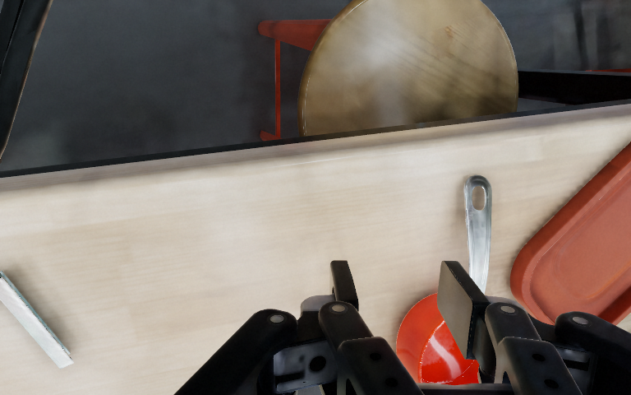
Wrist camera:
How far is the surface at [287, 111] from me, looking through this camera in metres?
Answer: 1.187 meters
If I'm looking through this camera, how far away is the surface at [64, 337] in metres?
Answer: 0.230 meters
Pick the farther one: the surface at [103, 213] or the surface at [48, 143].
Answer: the surface at [48, 143]
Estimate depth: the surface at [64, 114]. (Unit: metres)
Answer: 1.068 meters
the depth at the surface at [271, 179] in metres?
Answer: 0.227 meters
